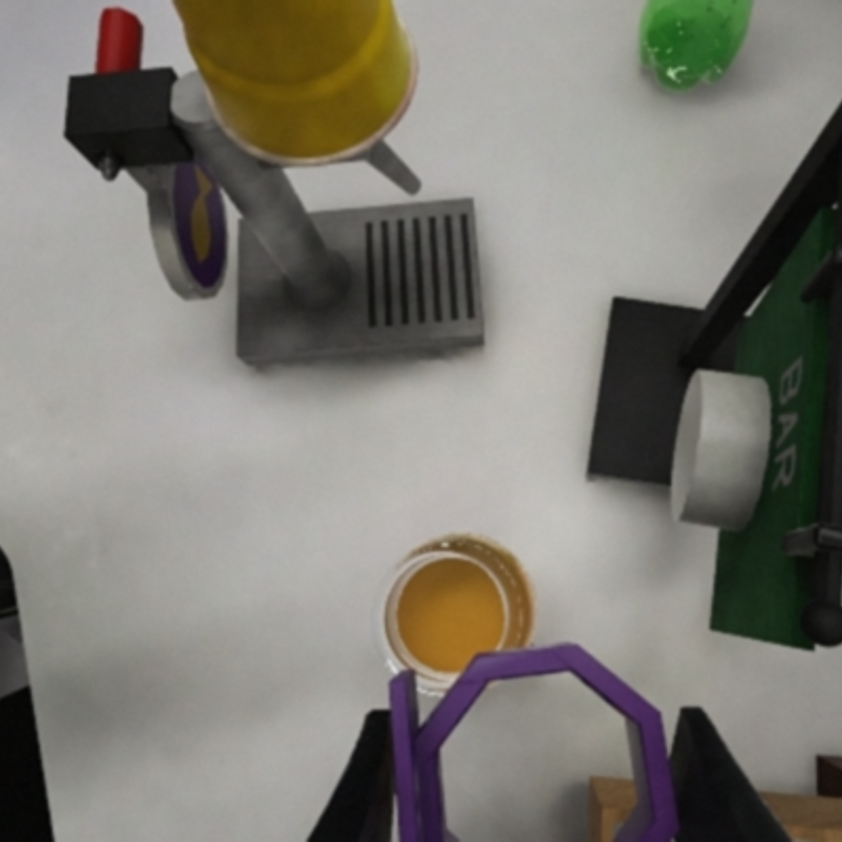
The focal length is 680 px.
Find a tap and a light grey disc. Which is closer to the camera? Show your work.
Tap: at (382, 306), depth ~ 37.2 cm
Light grey disc: at (729, 434), depth ~ 21.6 cm
Compare the depths: 21.6 < 37.2
Answer: light grey disc
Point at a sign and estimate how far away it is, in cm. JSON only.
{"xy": [803, 542], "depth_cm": 16.3}
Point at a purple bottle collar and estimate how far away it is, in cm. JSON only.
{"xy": [413, 805], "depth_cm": 10.8}
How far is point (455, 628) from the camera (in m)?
0.22
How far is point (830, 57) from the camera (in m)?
0.42
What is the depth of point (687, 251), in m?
0.39
